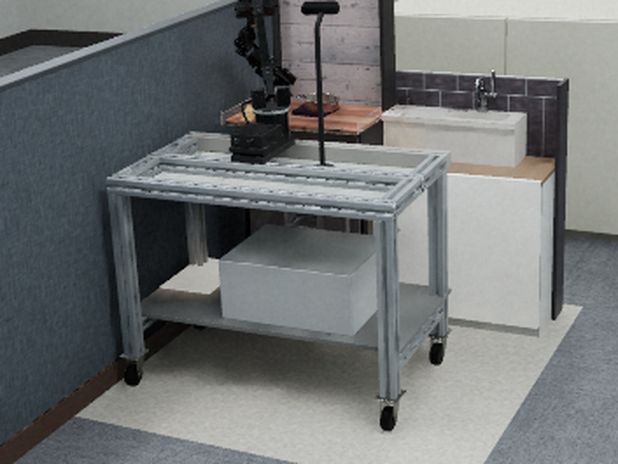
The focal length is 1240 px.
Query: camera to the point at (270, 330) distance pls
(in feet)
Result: 9.8
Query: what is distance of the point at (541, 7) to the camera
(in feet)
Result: 13.0
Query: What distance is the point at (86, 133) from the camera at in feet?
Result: 9.7
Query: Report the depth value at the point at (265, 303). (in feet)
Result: 9.9
